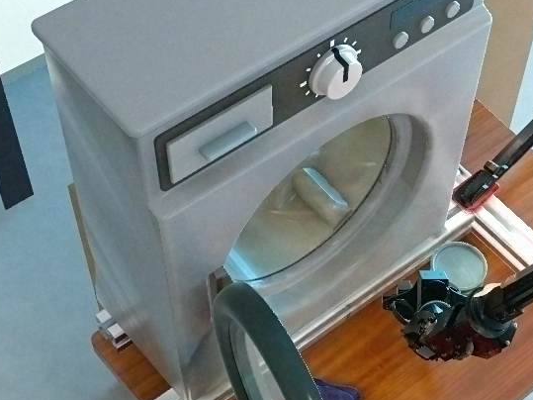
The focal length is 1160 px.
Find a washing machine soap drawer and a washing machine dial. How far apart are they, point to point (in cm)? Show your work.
Washing machine soap drawer: at (252, 109), depth ≈ 93.9 cm
Washing machine dial: at (339, 75), depth ≈ 96.8 cm
Difference in the image plane ≈ 7.6 cm
Depth difference = 96.8 − 93.9 = 2.9 cm
Straight-line distance = √(difference in the image plane² + depth difference²) = √(7.6² + 2.9²) = 8.1 cm
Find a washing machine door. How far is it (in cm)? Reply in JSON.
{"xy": [242, 315], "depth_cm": 96.9}
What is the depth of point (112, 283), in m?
1.19
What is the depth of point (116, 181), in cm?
97.3
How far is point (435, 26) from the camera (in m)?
1.06
